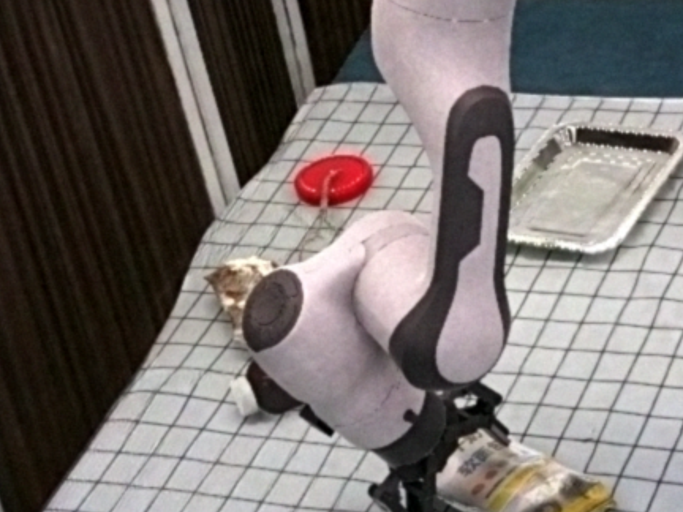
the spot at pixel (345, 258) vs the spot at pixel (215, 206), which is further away the spot at pixel (215, 206)
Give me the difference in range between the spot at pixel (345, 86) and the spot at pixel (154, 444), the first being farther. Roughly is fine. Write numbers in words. fifty-four centimetres
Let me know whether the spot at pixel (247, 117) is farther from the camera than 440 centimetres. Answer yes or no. no
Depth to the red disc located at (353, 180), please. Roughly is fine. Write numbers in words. two hundred fifty-six centimetres
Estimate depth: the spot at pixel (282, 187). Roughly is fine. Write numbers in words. two hundred sixty centimetres
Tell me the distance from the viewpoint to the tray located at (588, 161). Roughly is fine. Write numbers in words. two hundred fifty-one centimetres
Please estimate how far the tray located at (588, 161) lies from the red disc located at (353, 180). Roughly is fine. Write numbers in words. twenty-seven centimetres
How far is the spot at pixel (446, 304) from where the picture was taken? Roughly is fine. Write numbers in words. one hundred seventy-five centimetres
